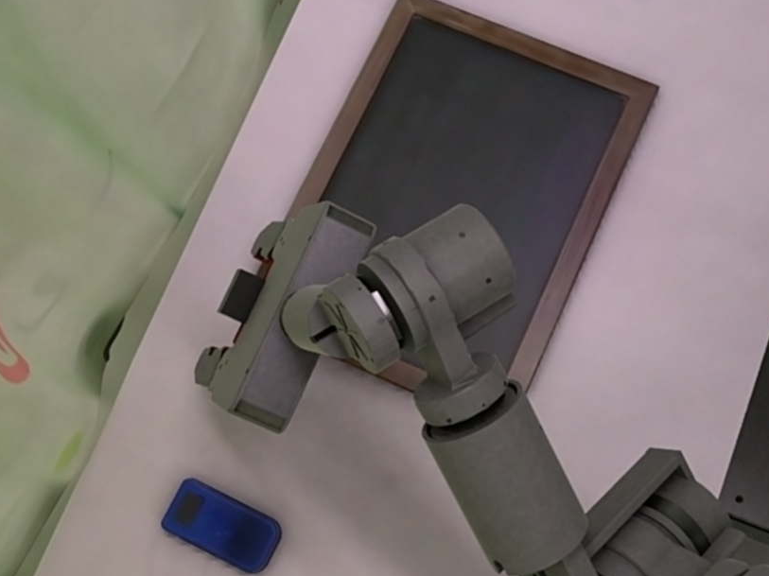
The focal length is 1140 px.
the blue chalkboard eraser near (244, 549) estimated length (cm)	11.2
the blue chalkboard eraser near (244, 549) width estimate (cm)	5.7
